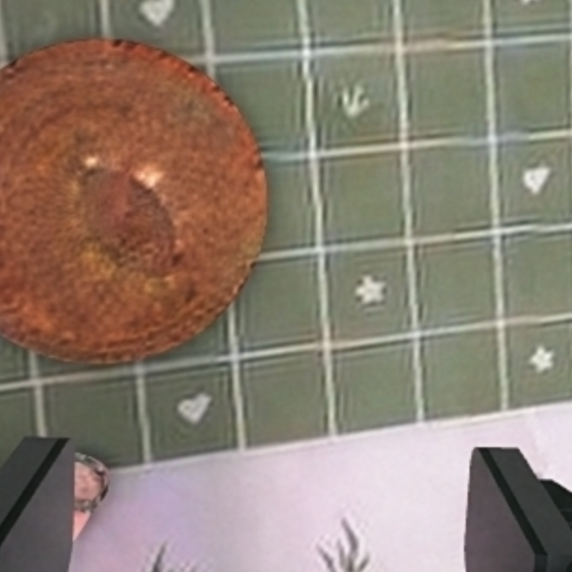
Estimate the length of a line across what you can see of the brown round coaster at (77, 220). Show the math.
Physical size: about 15.4 cm
Opposite edges: (98, 39), (98, 362)
Size in the image = 362 - 39 = 323 px
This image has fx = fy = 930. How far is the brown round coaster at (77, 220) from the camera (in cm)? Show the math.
Distance = focal length * physical size / size in the image = 930 * 15.4 / 323 = 44.3 cm
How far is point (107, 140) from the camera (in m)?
0.439
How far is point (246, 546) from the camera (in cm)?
48.2
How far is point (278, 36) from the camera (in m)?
0.459
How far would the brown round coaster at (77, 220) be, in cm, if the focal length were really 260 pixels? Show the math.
Distance = focal length * physical size / size in the image = 260 * 15.4 / 323 = 12.4 cm
